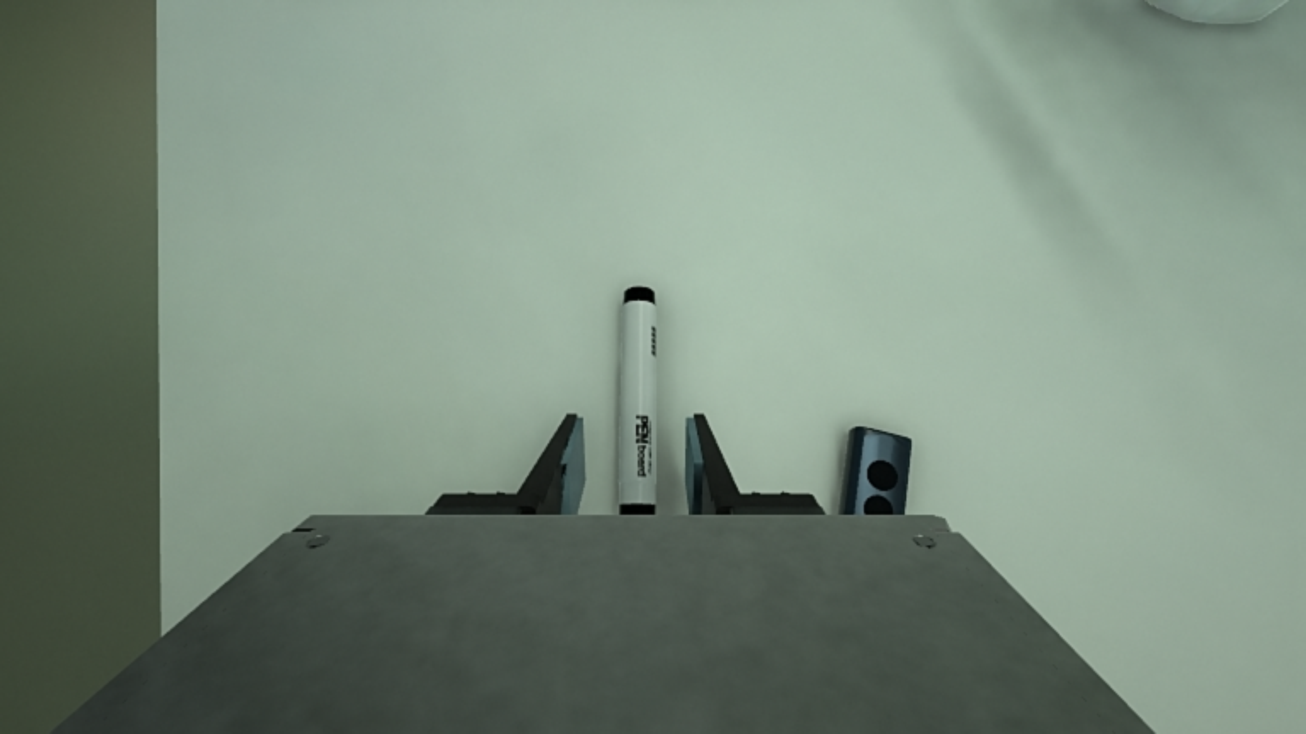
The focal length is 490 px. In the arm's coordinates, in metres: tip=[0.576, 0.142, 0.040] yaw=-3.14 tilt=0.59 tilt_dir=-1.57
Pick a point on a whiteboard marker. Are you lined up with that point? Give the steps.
Whiteboard marker: pixel (643, 415)
Where the gripper would land: (636, 453)
Offset right in the picture ≈ 0.003 m
Offset up in the picture ≈ 0.017 m
Picture right, in the arm's axes = (cos(yaw), sin(yaw)) = (cos(-3.14), sin(-3.14)) = (-1.000, -0.002)
Picture up, in the arm's axes = (-sin(yaw), cos(yaw)) = (0.002, -1.000)
Move = offset right × picture right + offset up × picture up = 0.003 × (-1.000, -0.002) + 0.017 × (0.002, -1.000) = (-0.003, -0.017) m
New position = tip + move = (0.576, 0.142) + (-0.003, -0.017) = (0.573, 0.125) m
Distance to move = √((-0.003)² + (-0.017)²) = 0.017 m
Lined up (within 0.02 m)? 0.017 < 0.02, so yes
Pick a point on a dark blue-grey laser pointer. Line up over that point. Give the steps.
Dark blue-grey laser pointer: pixel (876, 466)
Where the gripper would land: (636, 453)
Offset right in the picture ≈ 0.104 m
Offset up in the picture ≈ -0.005 m
Picture right, in the arm's axes = (cos(yaw), sin(yaw)) = (cos(-3.14), sin(-3.14)) = (-1.000, -0.002)
Picture up, in the arm's axes = (-sin(yaw), cos(yaw)) = (0.002, -1.000)
Move = offset right × picture right + offset up × picture up = 0.104 × (-1.000, -0.002) + (-0.005) × (0.002, -1.000) = (-0.104, 0.005) m
New position = tip + move = (0.576, 0.142) + (-0.104, 0.005) = (0.472, 0.147) m
Distance to move = √((-0.104)² + 0.005²) = 0.104 m
Lined up already (within 0.02 m)? 0.104 ≥ 0.02, so no
